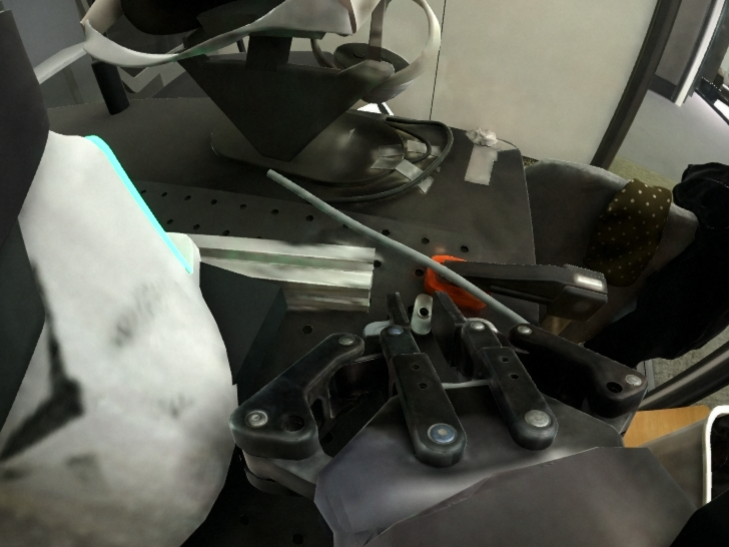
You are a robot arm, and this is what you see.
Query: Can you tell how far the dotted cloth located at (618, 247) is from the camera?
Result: 0.340 m
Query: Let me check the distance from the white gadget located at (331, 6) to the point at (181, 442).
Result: 0.152 m
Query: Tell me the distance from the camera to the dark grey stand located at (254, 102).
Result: 0.226 m
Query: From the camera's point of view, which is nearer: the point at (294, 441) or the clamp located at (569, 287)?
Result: The point at (294, 441)
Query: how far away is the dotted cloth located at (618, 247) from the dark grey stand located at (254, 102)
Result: 0.416 m
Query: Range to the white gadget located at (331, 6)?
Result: 0.097 m
